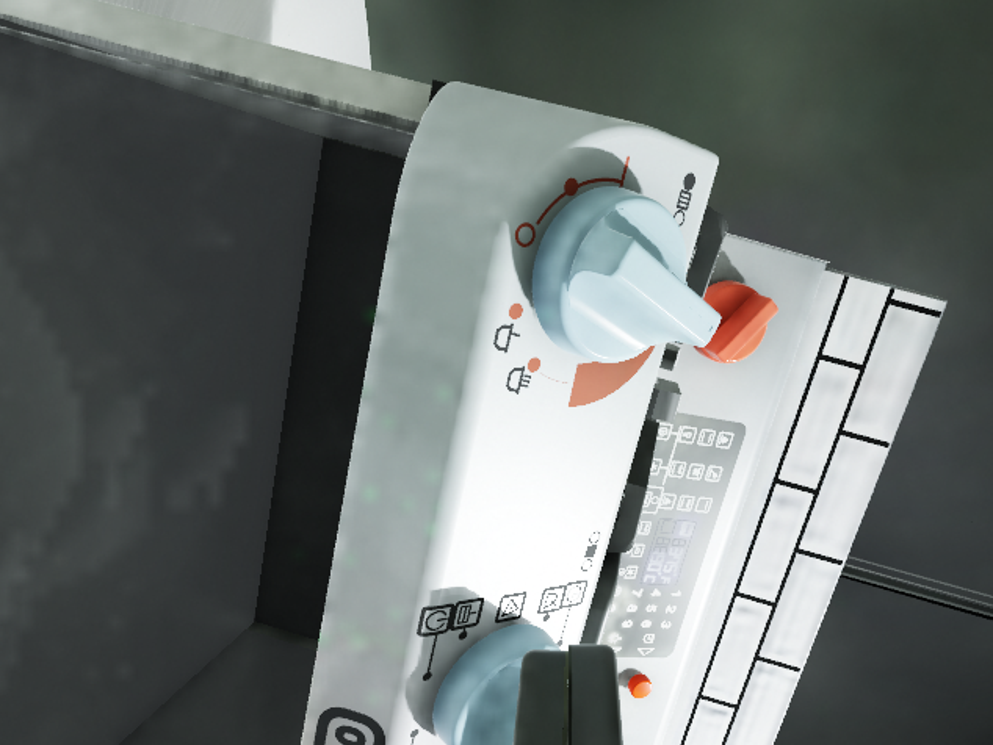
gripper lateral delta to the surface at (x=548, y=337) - 0.4cm to the left
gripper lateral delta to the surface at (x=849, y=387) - 16.2cm to the right
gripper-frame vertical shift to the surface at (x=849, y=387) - 6.2cm down
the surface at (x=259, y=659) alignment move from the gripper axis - 21.6cm to the left; 25.8cm down
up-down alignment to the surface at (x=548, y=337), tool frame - 3.5cm up
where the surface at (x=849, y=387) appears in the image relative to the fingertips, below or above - above
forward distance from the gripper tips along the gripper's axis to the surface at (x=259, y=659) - 29.5cm
